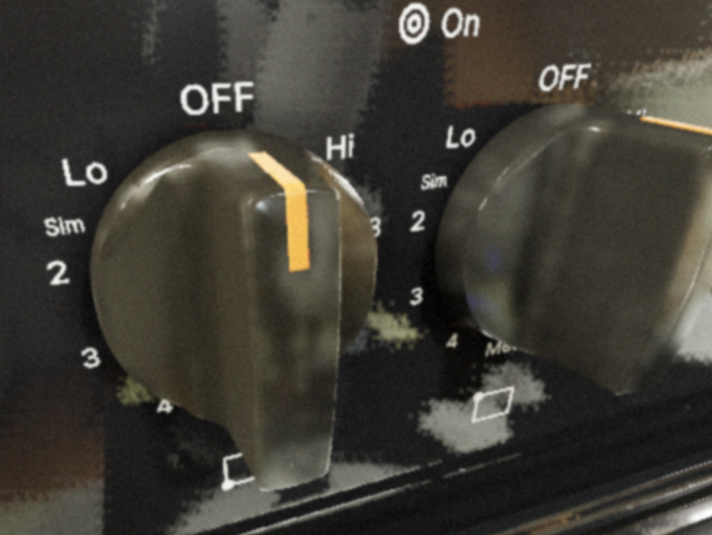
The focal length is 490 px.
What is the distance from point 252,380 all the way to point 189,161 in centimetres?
3.3

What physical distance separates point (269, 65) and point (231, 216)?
0.036m

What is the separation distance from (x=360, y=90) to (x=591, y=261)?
55 mm

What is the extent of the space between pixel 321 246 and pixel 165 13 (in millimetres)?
46

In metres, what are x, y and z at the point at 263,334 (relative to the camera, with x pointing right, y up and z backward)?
(-0.013, -0.009, -0.061)

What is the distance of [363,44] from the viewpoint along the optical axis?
0.093m

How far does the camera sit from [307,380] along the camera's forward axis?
6.6 centimetres

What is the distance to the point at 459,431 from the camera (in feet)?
0.474

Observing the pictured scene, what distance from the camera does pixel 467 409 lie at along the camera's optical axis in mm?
143

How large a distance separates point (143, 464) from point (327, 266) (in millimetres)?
73

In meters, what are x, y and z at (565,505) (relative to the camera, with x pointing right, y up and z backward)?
(0.116, -0.141, -0.297)

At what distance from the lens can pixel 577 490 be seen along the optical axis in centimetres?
30.2

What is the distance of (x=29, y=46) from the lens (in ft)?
0.224

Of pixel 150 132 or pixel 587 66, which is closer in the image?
pixel 150 132

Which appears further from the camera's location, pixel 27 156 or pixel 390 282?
pixel 390 282

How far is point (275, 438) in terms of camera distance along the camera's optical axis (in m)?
0.068

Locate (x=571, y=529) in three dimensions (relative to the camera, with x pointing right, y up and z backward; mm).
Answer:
(119, -153, -292)

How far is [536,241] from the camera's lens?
4.38 inches

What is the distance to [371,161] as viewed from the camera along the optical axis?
0.101 m

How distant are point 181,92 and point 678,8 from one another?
0.105 metres

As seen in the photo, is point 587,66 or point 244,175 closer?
point 244,175
